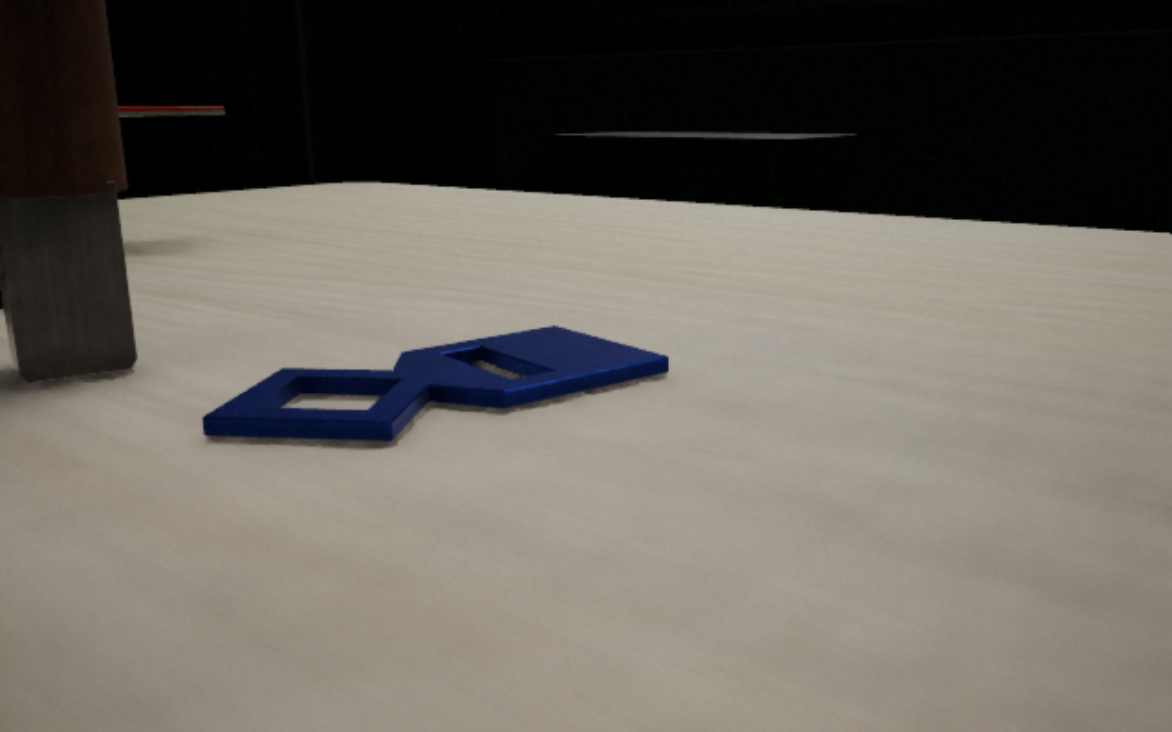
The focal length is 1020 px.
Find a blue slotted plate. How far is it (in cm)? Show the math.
Location: (548, 370)
Edge pixels: (203, 425), (658, 353)
Apparent span = √((658 − 203)² + (425 − 353)²) = 461 px
Real span ≈ 7.6 cm
Distance from the camera = focal length × real span / apparent span = 1020 × 7.6 / 461 = 16.8 cm
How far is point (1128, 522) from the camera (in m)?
0.115
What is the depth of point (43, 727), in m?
0.079
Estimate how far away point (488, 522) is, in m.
0.117
